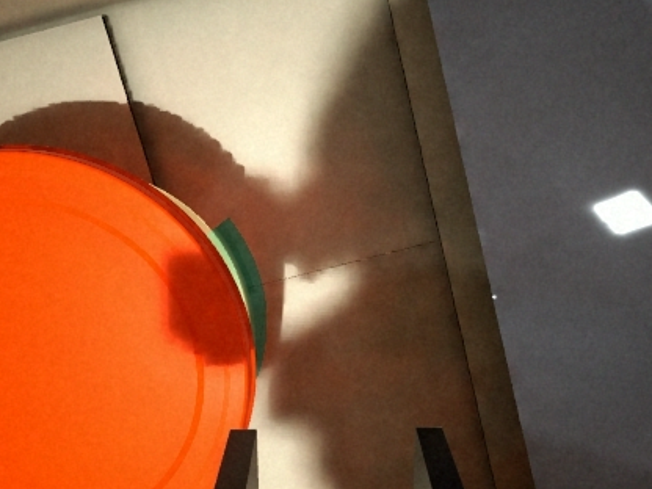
What's the distance from my viewpoint to the spot at [212, 453]? -> Its depth is about 22.8 centimetres.
If I'm looking through this camera, how far away is the spot at [431, 345]? -> Close to 30.3 centimetres.
Compared with the spot at [499, 340], is the spot at [638, 378] closer to the camera? -> yes
Estimate the distance between the camera and the spot at [105, 287]. -> 21.9 centimetres or so.
What's the z-distance of the spot at [176, 177] from the camera? -> The depth is 29.0 centimetres.
